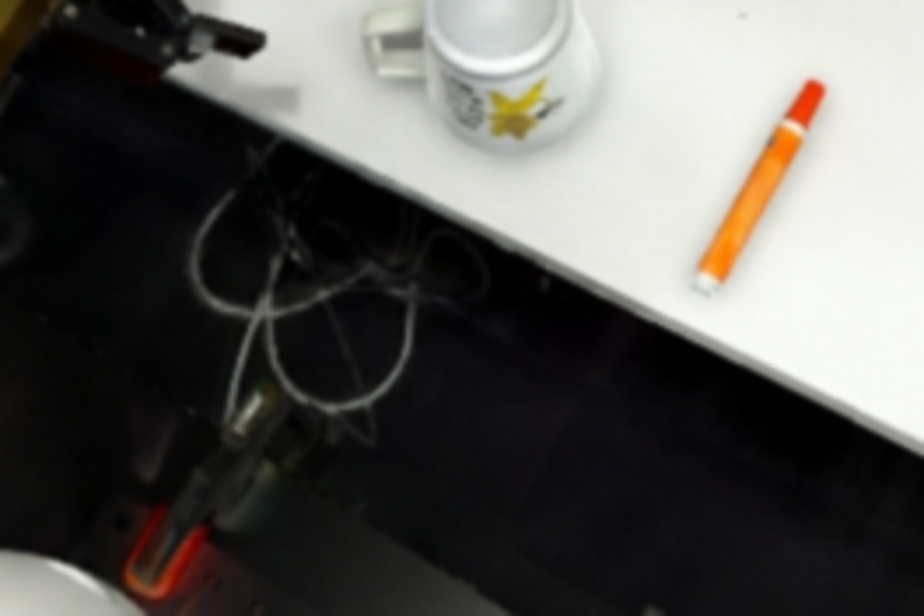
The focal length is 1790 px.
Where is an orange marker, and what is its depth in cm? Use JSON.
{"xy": [719, 257], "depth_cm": 92.2}
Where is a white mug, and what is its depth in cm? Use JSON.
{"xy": [509, 75], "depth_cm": 89.4}
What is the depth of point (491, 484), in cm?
161.2
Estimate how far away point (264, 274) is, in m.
1.707
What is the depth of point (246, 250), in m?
1.718
